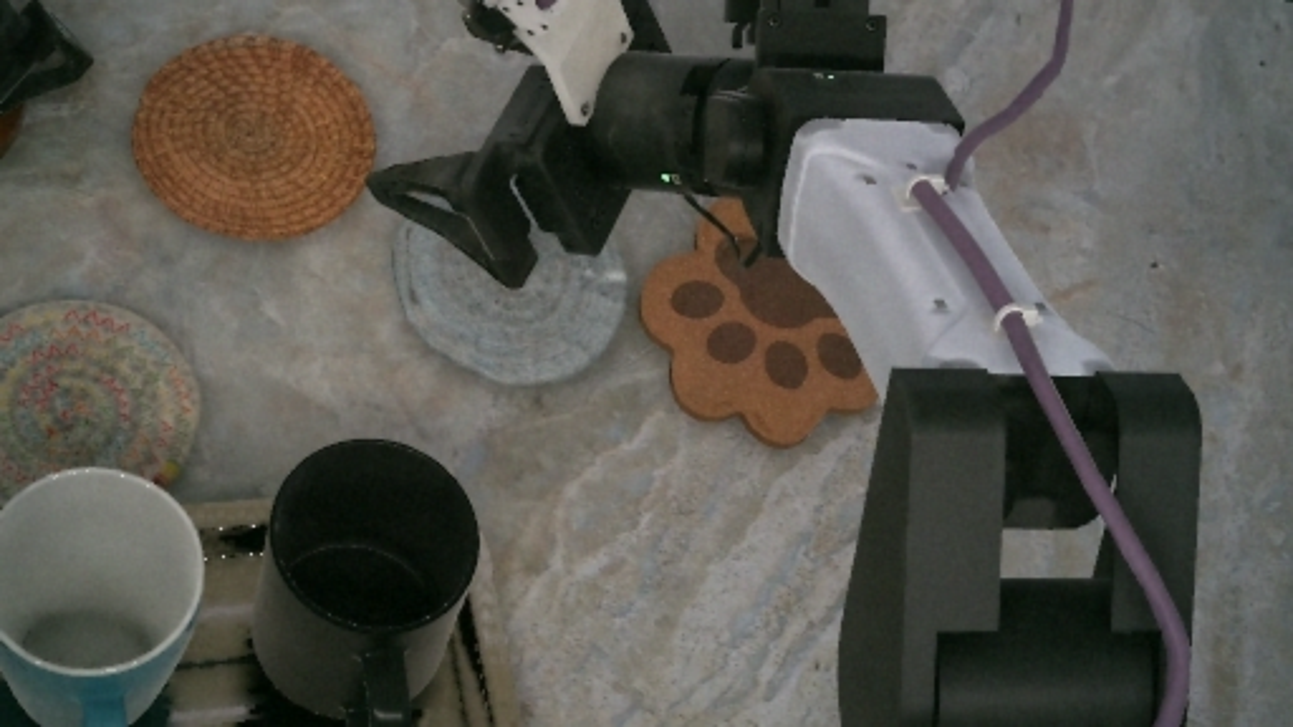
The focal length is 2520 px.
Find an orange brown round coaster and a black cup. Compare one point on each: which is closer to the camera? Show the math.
Orange brown round coaster: at (203, 117), depth ≈ 114.0 cm
Black cup: at (359, 634), depth ≈ 94.0 cm
Comparison: 94.0 < 114.0
Answer: black cup
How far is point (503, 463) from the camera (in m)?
1.096
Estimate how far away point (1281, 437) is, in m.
1.187
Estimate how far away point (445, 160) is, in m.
1.028
